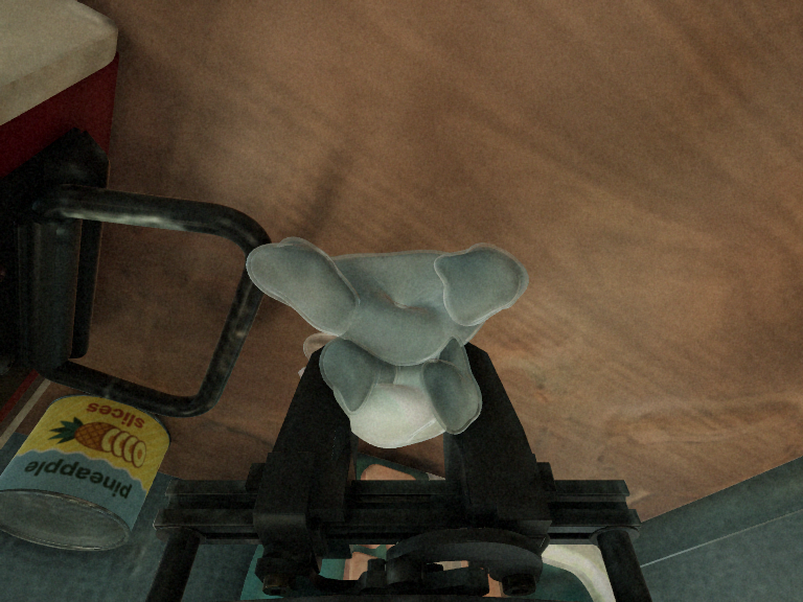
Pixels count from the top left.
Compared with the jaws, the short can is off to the left.
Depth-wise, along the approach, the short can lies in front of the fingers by 22 mm.
